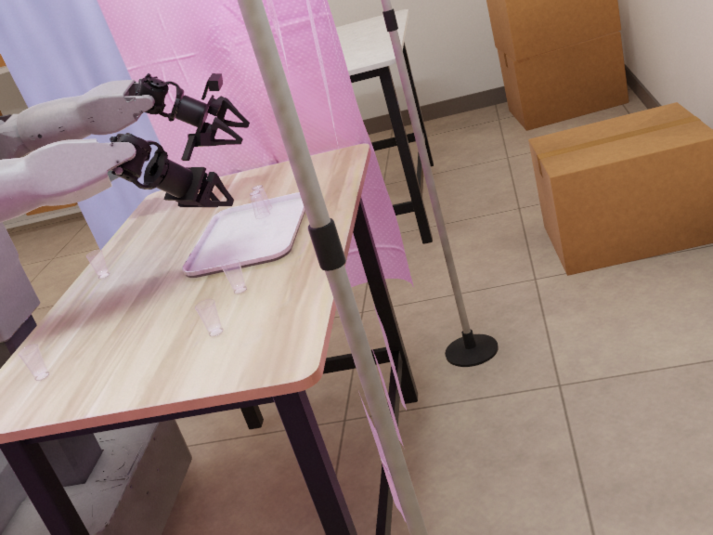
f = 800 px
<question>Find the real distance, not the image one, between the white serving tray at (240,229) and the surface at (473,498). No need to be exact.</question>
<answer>3 ft</answer>
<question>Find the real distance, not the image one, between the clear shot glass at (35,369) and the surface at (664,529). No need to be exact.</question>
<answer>4 ft</answer>
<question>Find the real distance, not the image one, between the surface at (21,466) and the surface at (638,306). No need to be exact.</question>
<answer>6 ft</answer>
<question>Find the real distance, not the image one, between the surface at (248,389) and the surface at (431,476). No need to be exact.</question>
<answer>3 ft</answer>
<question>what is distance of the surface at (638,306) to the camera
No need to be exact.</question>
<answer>8 ft</answer>
